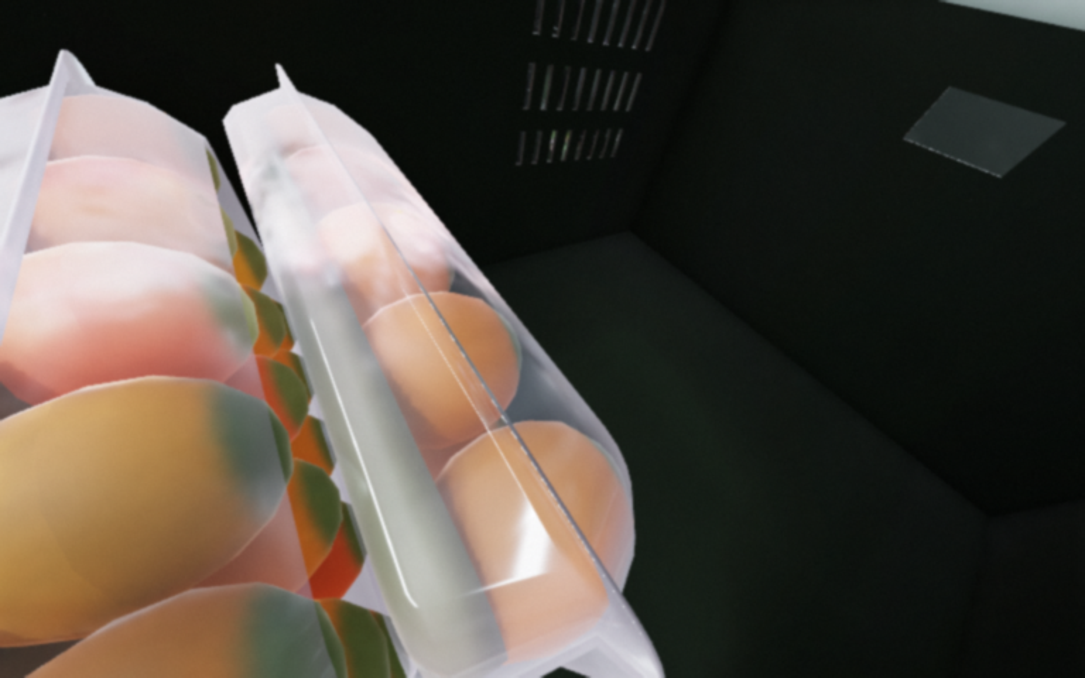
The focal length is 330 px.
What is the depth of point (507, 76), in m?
0.206
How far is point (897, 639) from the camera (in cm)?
17.6
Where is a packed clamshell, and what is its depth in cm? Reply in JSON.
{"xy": [437, 423], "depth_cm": 6.1}
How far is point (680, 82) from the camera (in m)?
0.289
